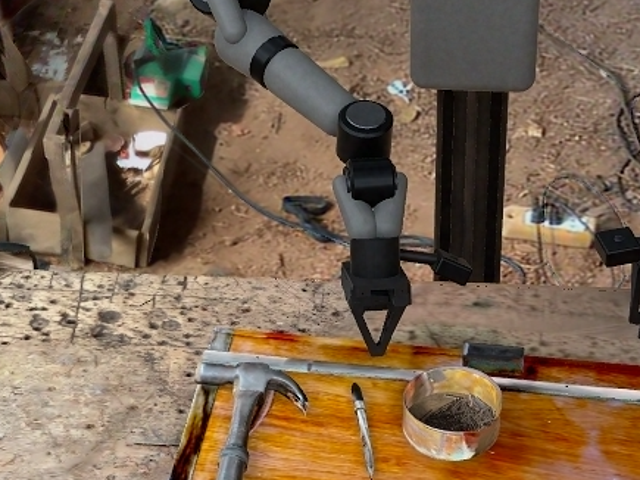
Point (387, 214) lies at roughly 2.4 m from the camera.
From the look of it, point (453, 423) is 2.4 m from the camera.
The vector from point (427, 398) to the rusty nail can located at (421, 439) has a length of 0.1 m.
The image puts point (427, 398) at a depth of 2.4 m.
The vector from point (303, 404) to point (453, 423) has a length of 0.2 m.
